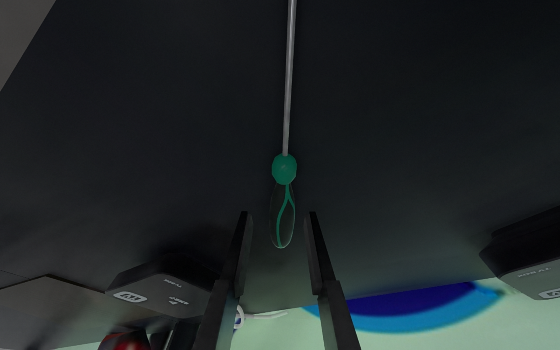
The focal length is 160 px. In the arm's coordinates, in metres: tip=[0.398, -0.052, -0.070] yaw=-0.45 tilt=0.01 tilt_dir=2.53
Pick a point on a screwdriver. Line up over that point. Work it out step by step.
Screwdriver: pixel (279, 172)
Spot straight below the gripper: (278, 216)
Gap right in the picture ≈ 0.000 m
Gap up in the picture ≈ 0.037 m
Picture right, in the arm's axes = (cos(yaw), sin(yaw)) = (cos(-0.45), sin(-0.45)) = (0.900, -0.435)
Picture up, in the arm's axes = (-sin(yaw), cos(yaw)) = (0.435, 0.900)
Move = gap right × picture right + gap up × picture up = 0.000 × (0.900, -0.435) + 0.037 × (0.435, 0.900) = (0.016, 0.033) m
New position = tip + move = (0.398, -0.052) + (0.016, 0.033) = (0.414, -0.019) m
Length of the move = √(0.016² + 0.033²) = 0.037 m
Lined up already (within 0.02 m)? 0.037 ≥ 0.02, so no
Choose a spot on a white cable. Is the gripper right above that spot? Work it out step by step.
White cable: pixel (239, 308)
Spot straight below the gripper: (278, 216)
Gap right in the picture ≈ -0.070 m
Gap up in the picture ≈ -0.257 m
Picture right, in the arm's axes = (cos(yaw), sin(yaw)) = (cos(-0.45), sin(-0.45)) = (0.900, -0.435)
Picture up, in the arm's axes = (-sin(yaw), cos(yaw)) = (0.435, 0.900)
Move = gap right × picture right + gap up × picture up = -0.070 × (0.900, -0.435) + (-0.257) × (0.435, 0.900) = (-0.175, -0.201) m
New position = tip + move = (0.398, -0.052) + (-0.175, -0.201) = (0.223, -0.253) m
Length of the move = √((-0.175)² + (-0.201)²) = 0.267 m
Lined up (within 0.02 m)? 0.267 ≥ 0.02, so no
